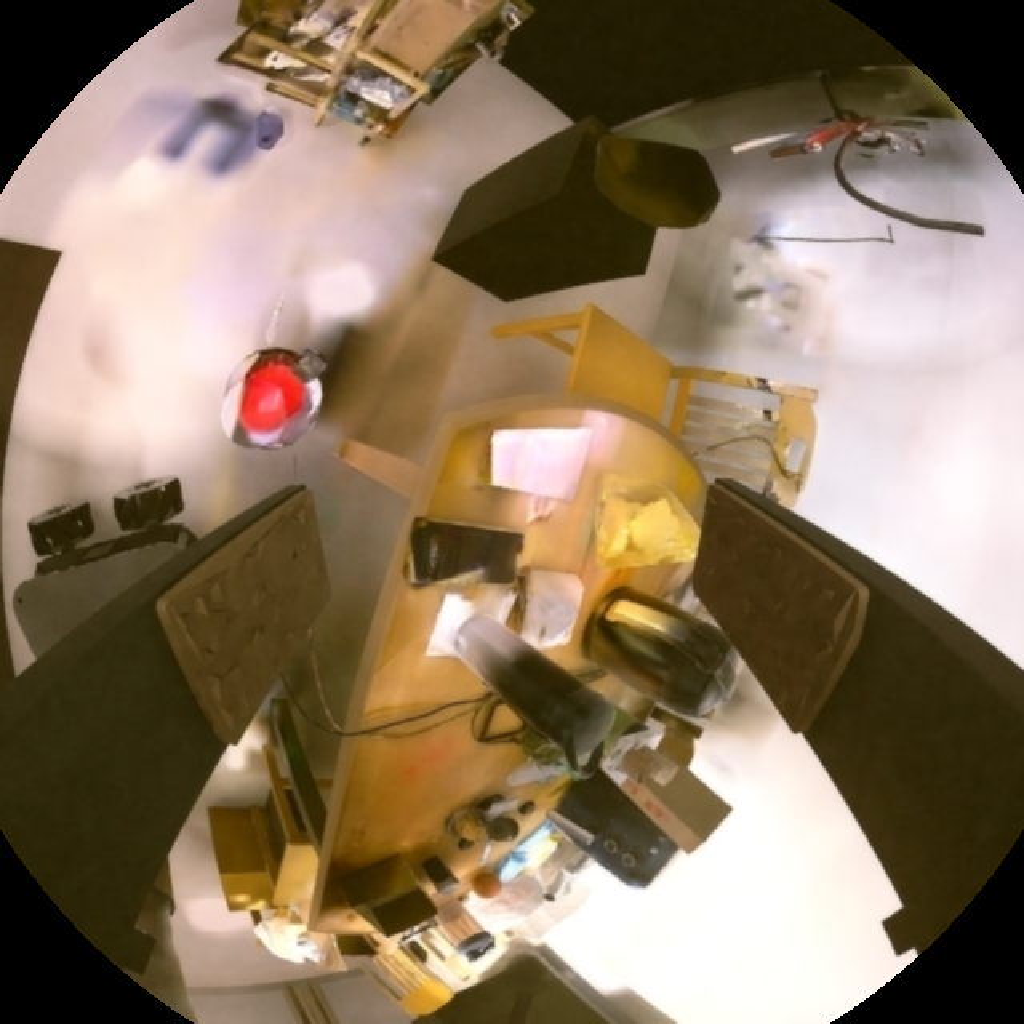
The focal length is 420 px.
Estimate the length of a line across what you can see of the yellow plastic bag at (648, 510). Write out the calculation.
Real span ≈ 11.9 cm
Edges: (648, 480), (648, 564)
Span in the image = 564 - 480 = 84 px
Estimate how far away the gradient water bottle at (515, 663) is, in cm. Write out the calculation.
Real span ≈ 6.7 cm
Edges: (494, 691), (531, 644)
Span in the image = sqrt((531 - 494)^2 + (691 - 644)^2) = 60 px
Distance = focal length * real span / span in the image = 420 * 6.7 / 60 = 46.9 cm
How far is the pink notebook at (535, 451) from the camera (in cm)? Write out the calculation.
Real span ≈ 8.0 cm
Edges: (528, 492), (540, 428)
Span in the image = sqrt((540 - 528)^2 + (492 - 428)^2) = 65 px
Distance = focal length * real span / span in the image = 420 * 8.0 / 65 = 51.7 cm
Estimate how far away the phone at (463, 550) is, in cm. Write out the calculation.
Real span ≈ 7.2 cm
Edges: (459, 583), (467, 523)
Span in the image = sqrt((467 - 459)^2 + (583 - 523)^2) = 61 px
Distance = focal length * real span / span in the image = 420 * 7.2 / 61 = 49.6 cm
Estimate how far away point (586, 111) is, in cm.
108.7
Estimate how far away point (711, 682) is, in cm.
50.3
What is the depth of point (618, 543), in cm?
51.3
